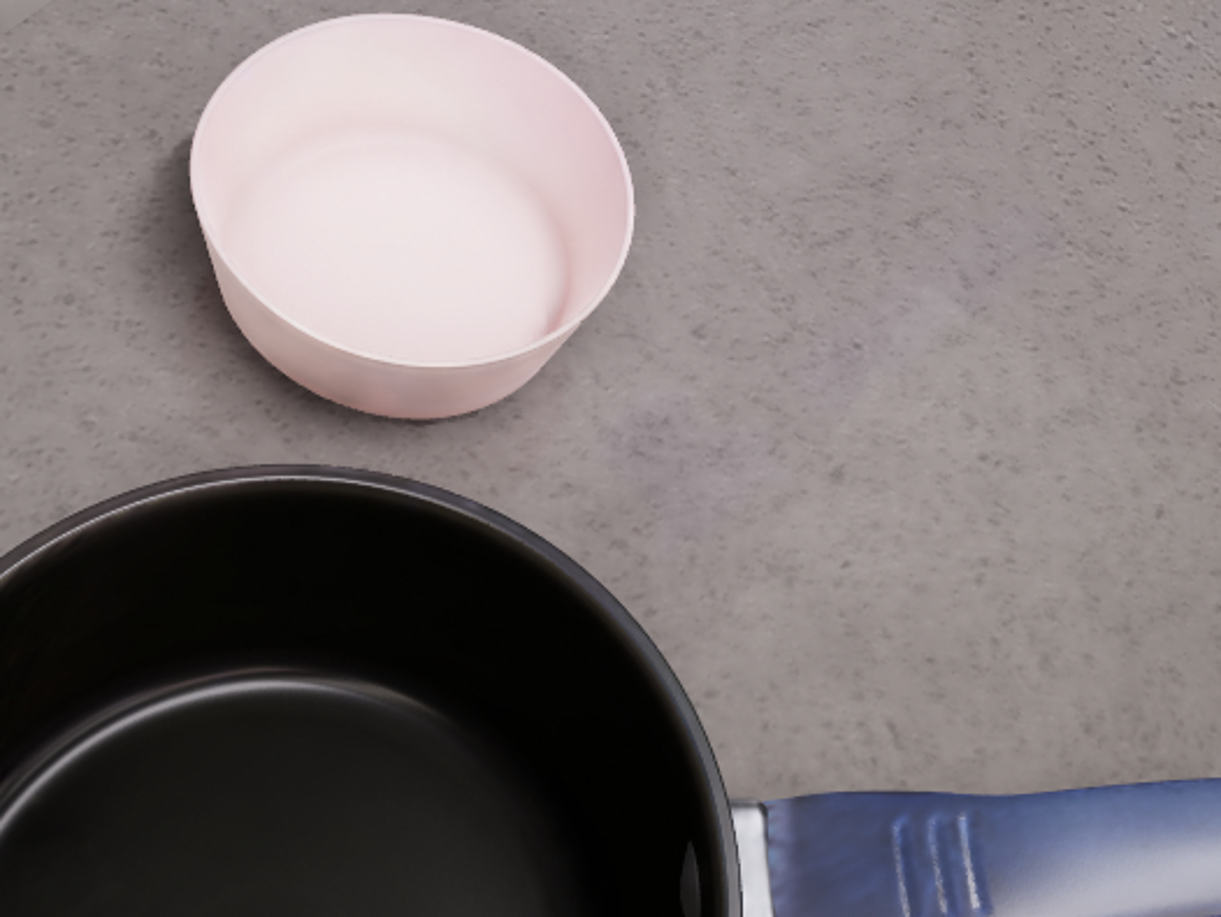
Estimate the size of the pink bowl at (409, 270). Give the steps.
Physical size ≈ 11.7 cm
Edges: (257, 349), (546, 60)
Apparent size = √((546 − 257)² + (349 − 60)²) = 409 px
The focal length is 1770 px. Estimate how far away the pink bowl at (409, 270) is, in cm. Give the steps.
Depth = focal length × physical size ÷ apparent size = 1770 × 11.7 ÷ 409 = 50.6 cm
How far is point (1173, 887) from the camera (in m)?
0.351
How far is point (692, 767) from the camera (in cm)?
35.8
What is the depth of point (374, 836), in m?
0.415
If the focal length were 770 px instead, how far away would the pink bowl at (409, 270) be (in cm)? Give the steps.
Depth = focal length × physical size ÷ apparent size = 770 × 11.7 ÷ 409 = 22.0 cm
